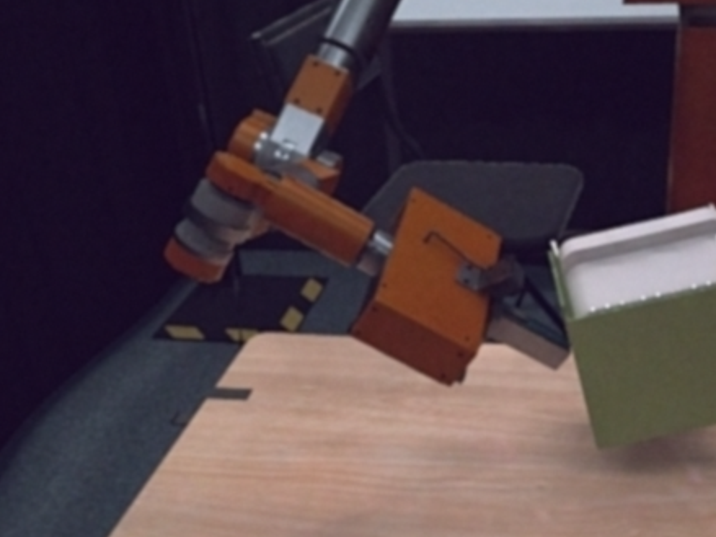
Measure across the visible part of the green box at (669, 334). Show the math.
Actual size ~ 17.0 cm
Edges: (643, 223), (692, 428)
Size in the image = sqrt((692 - 643)**2 + (428 - 223)**2) = 211 px
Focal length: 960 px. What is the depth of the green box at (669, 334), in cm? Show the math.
Distance from the camera = focal length * actual size / size in the image = 960 * 17.0 / 211 = 77.3 cm
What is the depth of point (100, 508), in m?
1.790
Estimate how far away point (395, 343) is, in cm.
71.4
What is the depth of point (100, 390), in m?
2.152
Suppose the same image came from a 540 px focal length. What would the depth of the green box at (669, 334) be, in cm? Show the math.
Distance from the camera = focal length * actual size / size in the image = 540 * 17.0 / 211 = 43.5 cm
